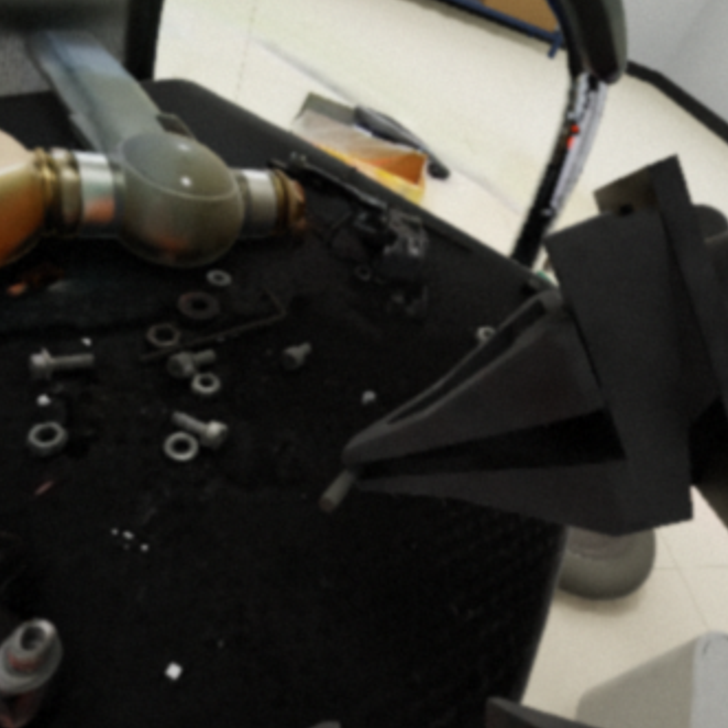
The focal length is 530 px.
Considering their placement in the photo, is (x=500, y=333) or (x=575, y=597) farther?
(x=575, y=597)

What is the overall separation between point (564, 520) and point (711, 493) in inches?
2.23

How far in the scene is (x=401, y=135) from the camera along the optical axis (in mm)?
1626

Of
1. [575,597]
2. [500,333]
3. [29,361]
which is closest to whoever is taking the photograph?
[500,333]

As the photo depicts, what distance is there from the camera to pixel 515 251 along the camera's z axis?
1.319 ft

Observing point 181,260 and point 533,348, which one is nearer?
point 533,348

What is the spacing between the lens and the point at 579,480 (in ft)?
0.40

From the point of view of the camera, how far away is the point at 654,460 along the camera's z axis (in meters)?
0.12

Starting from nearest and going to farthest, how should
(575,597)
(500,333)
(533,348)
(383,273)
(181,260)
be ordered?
(533,348) < (500,333) < (181,260) < (383,273) < (575,597)

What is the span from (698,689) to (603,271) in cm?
49.8

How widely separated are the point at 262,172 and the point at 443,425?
0.23 meters

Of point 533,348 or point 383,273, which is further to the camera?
point 383,273

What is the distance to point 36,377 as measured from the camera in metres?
0.21

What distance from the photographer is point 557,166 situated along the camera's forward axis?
0.35 meters

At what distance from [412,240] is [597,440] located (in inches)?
8.22

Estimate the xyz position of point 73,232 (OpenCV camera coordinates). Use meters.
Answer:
(-0.134, -0.062, 0.251)

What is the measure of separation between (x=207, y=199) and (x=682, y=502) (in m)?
0.23

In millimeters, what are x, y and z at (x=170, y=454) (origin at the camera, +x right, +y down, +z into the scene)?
(-72, 33, 206)

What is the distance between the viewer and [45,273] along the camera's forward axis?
24.3 cm

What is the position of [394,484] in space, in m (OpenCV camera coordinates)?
(0.009, 0.034, 0.154)

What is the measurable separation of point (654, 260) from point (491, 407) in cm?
4.7

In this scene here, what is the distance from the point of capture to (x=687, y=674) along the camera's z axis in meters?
0.46

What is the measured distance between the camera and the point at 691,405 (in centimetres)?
11.3
